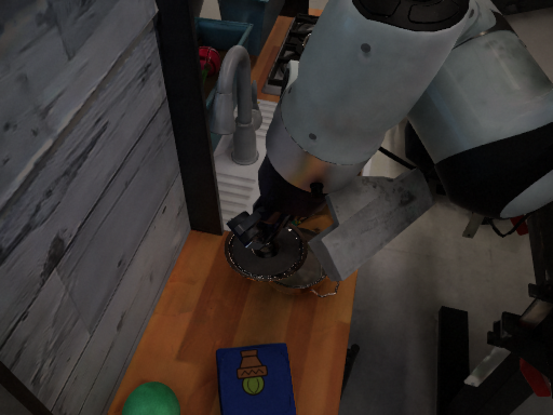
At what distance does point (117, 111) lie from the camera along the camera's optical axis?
1.430 ft

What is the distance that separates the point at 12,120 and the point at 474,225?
0.696 m

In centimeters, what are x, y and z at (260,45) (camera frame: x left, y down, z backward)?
(3.0, -31.0, -92.9)

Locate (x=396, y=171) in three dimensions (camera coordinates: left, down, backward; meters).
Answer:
(-0.407, -0.122, -1.637)

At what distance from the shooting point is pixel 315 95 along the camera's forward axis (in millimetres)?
326

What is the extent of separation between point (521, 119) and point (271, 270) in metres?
0.330

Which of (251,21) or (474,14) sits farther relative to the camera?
(251,21)

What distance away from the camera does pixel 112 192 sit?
17.92 inches

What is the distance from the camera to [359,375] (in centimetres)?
116.1

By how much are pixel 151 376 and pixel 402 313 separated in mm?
862

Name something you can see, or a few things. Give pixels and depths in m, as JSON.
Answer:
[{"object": "grey faucet", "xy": [219, 110], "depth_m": 0.633}]

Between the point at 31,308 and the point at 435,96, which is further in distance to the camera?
the point at 31,308

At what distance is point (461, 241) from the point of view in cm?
144.3

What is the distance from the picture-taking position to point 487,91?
1.050 ft

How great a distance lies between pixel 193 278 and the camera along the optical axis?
0.654 metres

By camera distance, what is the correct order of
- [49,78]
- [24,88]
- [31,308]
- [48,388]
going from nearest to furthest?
[24,88] < [49,78] < [31,308] < [48,388]

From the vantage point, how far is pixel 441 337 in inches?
47.14

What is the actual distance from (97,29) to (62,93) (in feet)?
0.211
